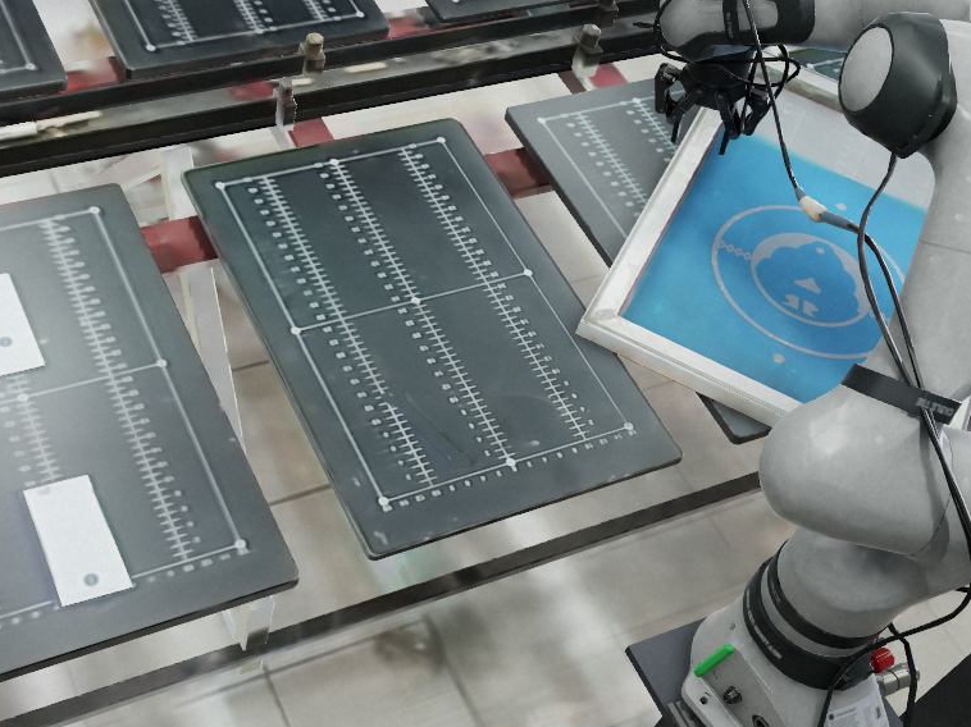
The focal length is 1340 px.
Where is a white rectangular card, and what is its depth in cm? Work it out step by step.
Location: (95, 572)
Edge pixels: (43, 550), (108, 528)
Size in the image = √((108 - 43)² + (550 - 528)²) = 69 px
Physical size ≈ 6.9 cm
Depth = focal length · physical size / size in the image = 1340 · 6.9 / 69 = 134.0 cm
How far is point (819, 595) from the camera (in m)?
1.159
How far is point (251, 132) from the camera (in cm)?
298.8
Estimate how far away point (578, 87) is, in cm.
199.3
